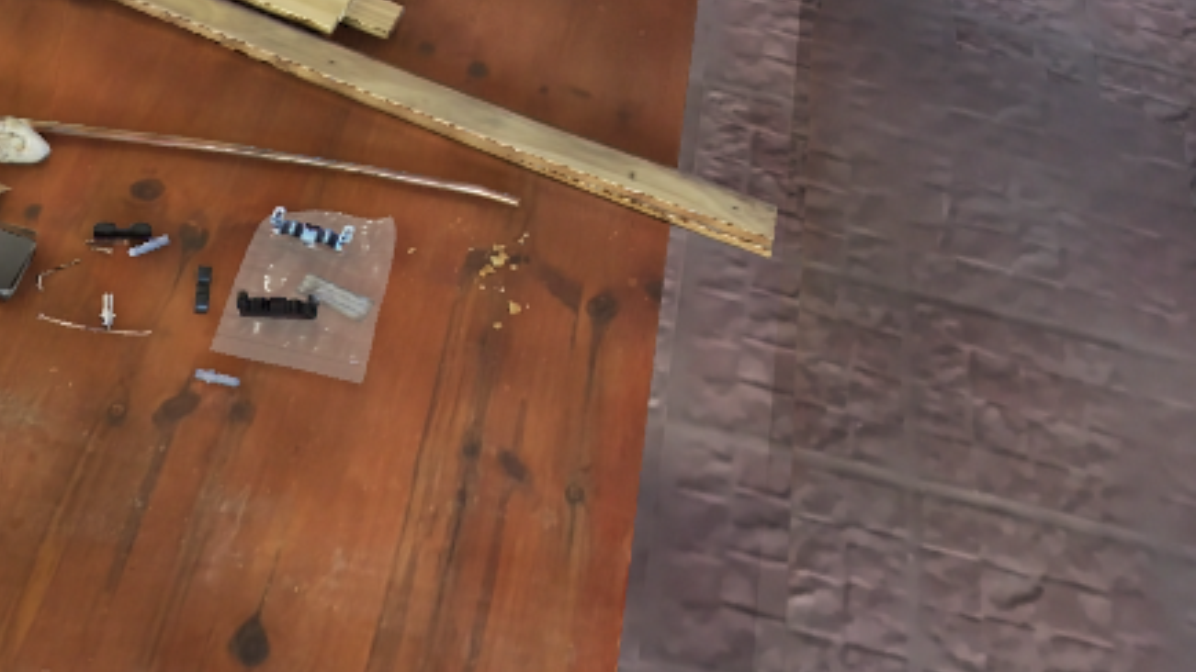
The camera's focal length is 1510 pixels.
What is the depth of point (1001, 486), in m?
2.307
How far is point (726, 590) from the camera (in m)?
2.099
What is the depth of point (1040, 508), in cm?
229.2
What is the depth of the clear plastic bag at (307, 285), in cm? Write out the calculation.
Real size ≈ 12.9 cm
Edges: (240, 271), (382, 302)
Size in the image = √((382 − 240)² + (302 − 271)²) = 145 px
Depth = focal length × real size ÷ size in the image = 1510 × 12.9 ÷ 145 = 134.3 cm
